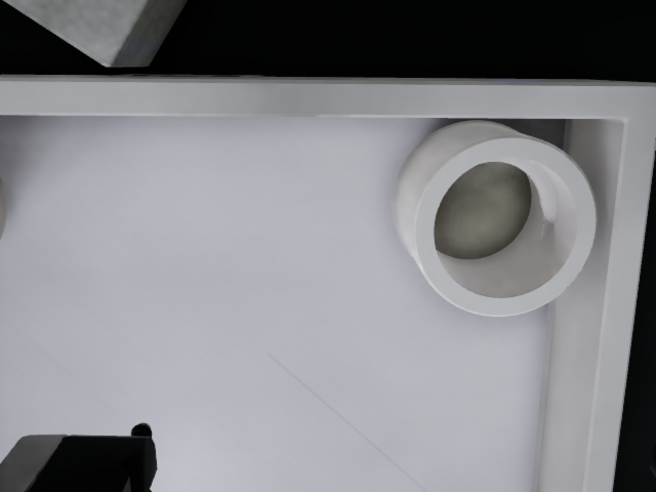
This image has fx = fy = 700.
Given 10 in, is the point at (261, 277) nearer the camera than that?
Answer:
yep
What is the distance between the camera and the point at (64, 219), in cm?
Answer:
14.3
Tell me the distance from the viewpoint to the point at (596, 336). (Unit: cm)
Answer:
12.9
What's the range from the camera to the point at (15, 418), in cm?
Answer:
15.4
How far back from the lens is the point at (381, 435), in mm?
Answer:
158
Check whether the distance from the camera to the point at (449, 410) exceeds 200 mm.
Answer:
nope
